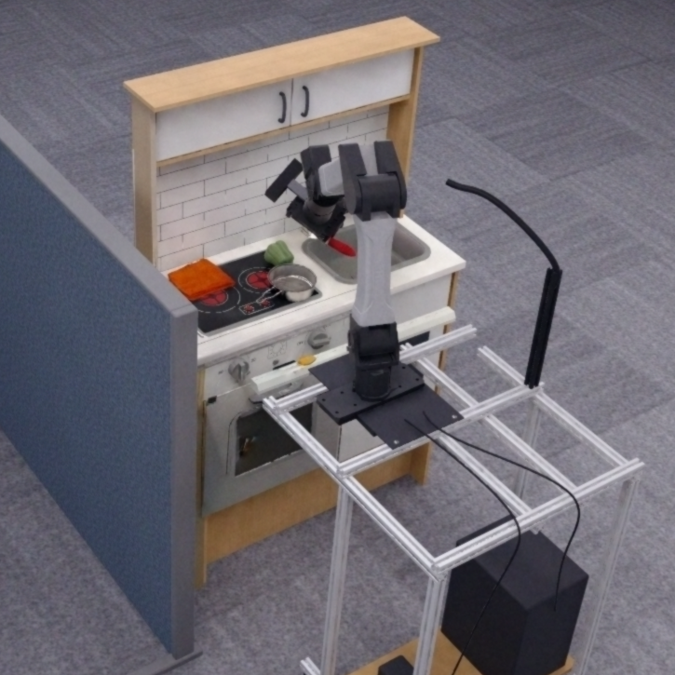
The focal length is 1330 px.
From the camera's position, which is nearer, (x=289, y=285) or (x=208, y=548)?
(x=289, y=285)

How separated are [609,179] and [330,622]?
7.872 feet

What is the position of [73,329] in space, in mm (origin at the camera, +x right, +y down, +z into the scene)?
(-512, -16, 2568)

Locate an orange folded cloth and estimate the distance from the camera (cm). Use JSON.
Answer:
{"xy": [188, 281], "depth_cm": 262.0}

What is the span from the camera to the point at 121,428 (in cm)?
251.8

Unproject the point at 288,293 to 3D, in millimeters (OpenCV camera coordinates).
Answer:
(-96, -85, 2591)

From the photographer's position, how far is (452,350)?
358.9 cm

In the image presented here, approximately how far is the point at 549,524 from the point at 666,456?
16.42 inches

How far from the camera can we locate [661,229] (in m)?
4.172

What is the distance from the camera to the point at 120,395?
2468mm

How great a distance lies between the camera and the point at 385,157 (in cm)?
222.0

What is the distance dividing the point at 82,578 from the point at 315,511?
54.6cm

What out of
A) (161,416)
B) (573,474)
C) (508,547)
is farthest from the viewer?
(573,474)

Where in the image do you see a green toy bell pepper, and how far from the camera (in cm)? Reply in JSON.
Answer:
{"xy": [279, 249], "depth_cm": 267.4}

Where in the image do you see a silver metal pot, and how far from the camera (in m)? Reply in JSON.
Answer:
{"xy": [295, 287], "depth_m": 2.645}

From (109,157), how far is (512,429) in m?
1.707

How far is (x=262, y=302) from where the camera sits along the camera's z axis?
8.358 ft

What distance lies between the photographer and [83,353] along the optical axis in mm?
2563

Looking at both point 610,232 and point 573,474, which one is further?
point 610,232

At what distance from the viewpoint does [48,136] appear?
14.310ft
